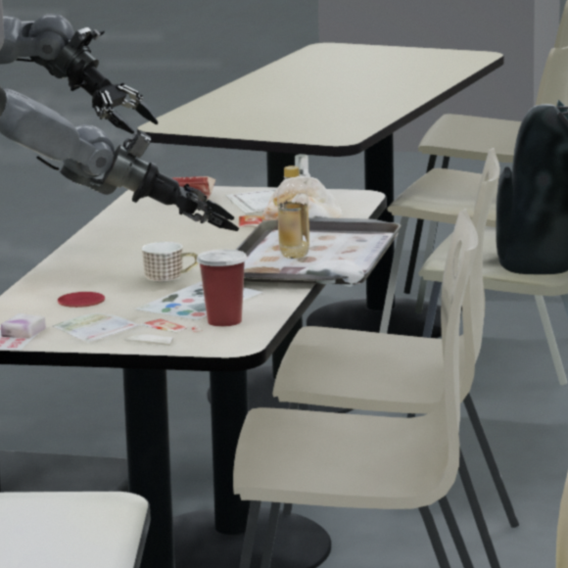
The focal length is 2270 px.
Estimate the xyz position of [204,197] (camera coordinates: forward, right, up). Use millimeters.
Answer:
(4263, -150, 162)

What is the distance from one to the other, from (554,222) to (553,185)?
0.09 metres

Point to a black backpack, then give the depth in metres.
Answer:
(544, 228), 5.341 metres

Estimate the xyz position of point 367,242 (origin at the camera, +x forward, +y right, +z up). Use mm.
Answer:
(4573, 168, 84)

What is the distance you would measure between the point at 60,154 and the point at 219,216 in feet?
1.04

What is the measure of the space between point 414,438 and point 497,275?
1.07 m

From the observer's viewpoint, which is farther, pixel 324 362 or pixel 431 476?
pixel 324 362

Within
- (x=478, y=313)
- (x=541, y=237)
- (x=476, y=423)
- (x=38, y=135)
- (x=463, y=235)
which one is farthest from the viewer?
(x=541, y=237)

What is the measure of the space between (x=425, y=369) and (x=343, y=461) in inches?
22.51

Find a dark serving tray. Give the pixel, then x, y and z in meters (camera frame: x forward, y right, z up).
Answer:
[369,227], at (4.661, 0.175, 0.115)

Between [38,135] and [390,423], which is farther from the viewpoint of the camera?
[390,423]

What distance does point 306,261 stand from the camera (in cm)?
444.4

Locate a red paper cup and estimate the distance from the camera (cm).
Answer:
(229,280), 404.6 cm

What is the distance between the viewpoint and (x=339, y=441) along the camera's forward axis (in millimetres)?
4390

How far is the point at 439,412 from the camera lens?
4475 mm

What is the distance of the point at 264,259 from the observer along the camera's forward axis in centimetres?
448.0

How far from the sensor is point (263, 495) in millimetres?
4135

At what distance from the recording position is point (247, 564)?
4.20 m

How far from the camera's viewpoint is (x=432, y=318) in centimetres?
548.3

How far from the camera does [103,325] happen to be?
409.3 centimetres

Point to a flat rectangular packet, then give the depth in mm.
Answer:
[93, 324], 4102 mm
